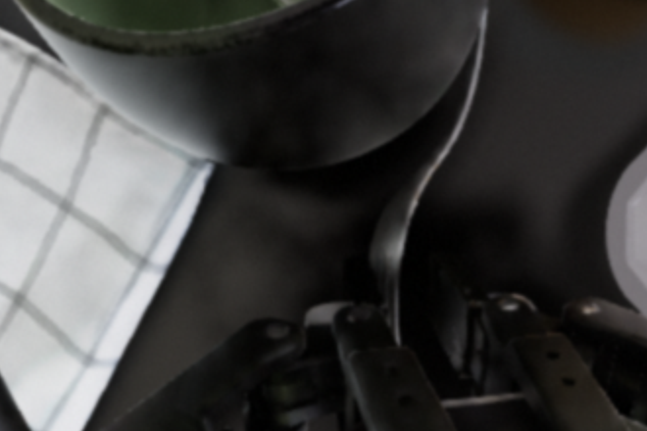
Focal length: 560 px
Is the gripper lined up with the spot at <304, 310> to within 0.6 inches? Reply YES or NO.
NO
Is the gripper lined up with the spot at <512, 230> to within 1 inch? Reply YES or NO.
NO
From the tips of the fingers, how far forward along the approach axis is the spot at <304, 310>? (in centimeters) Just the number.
0.9
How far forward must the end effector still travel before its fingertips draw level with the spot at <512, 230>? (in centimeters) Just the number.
0.6
